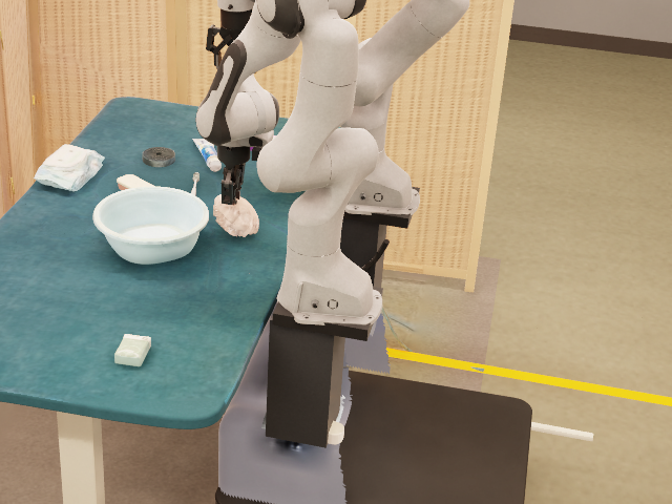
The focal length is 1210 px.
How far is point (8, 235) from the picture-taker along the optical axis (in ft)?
9.097

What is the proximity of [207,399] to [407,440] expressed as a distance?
93.4 centimetres

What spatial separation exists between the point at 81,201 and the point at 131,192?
185 mm

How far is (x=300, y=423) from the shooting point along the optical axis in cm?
265.9

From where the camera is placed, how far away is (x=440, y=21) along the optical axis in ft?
8.796

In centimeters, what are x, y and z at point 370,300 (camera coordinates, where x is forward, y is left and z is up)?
(252.8, -7.2, -10.2)

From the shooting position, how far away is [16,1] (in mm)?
3524

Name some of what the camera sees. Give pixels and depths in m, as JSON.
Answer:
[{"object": "pale blue basin", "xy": [128, 227], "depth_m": 2.826}, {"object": "round disc", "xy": [153, 156], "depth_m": 3.127}]

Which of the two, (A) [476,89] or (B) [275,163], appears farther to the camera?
(A) [476,89]

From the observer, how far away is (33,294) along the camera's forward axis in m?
2.567

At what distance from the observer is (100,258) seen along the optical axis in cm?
270.9

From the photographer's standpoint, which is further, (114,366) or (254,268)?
(254,268)

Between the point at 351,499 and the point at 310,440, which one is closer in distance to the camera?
the point at 310,440

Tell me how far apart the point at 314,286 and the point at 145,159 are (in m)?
0.842

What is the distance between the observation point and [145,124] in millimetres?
3339

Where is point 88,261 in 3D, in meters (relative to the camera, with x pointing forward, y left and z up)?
(2.694, 0.554, -0.022)

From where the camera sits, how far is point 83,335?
2.447 meters

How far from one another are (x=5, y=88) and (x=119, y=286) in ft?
3.492
